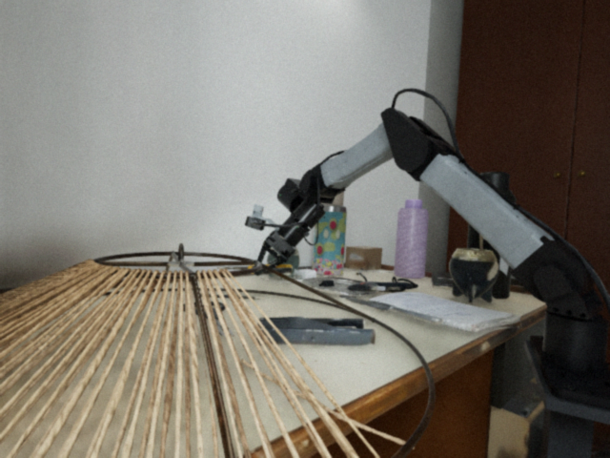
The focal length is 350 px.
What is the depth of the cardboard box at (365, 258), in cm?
124.0
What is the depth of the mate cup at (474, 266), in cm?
77.1
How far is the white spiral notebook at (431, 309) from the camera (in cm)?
62.6
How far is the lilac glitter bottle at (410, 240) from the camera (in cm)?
107.5
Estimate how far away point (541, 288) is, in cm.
42.5
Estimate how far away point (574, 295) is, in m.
0.406
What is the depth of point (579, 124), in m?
1.424
